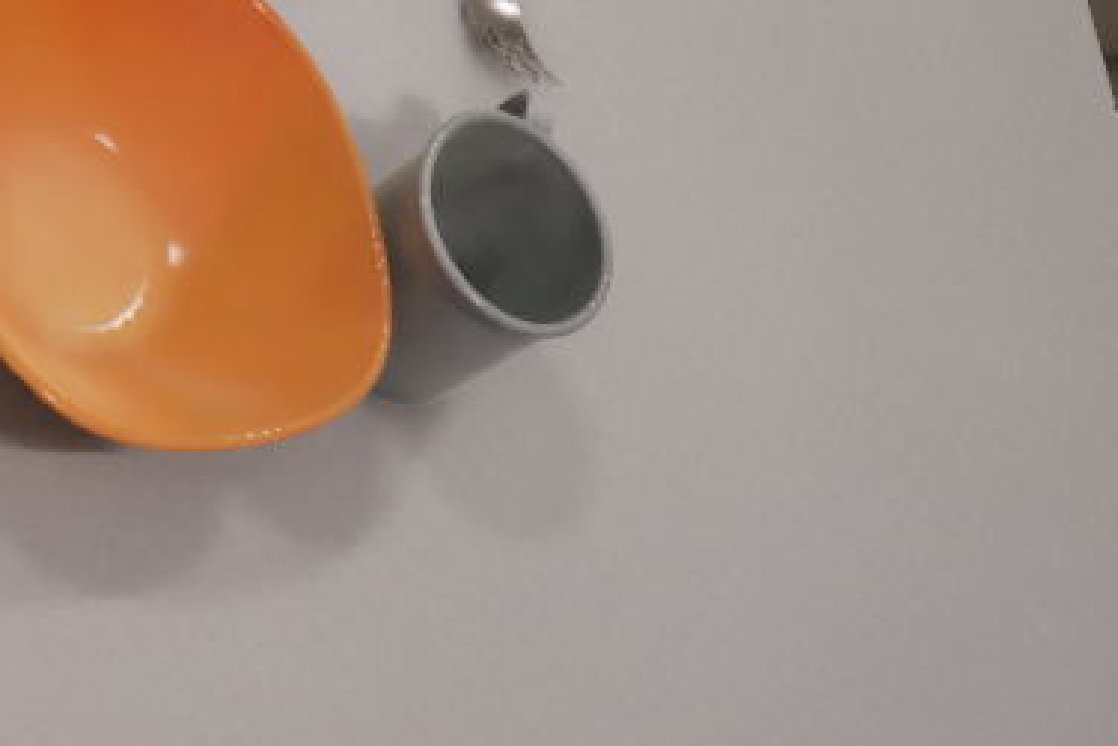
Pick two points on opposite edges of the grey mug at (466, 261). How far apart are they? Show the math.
Physical size ≈ 8.2 cm
Endpoints: (413, 154), (514, 356)
Apparent size = √((514 − 413)² + (356 − 154)²) = 226 px
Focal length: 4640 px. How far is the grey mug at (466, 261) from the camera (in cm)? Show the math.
Depth = focal length × physical size ÷ apparent size = 4640 × 8.2 ÷ 226 = 168.4 cm
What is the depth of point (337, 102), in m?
1.764
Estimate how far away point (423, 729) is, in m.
1.671
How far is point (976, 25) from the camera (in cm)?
200.3
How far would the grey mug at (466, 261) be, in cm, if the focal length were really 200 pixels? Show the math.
Depth = focal length × physical size ÷ apparent size = 200 × 8.2 ÷ 226 = 7.3 cm
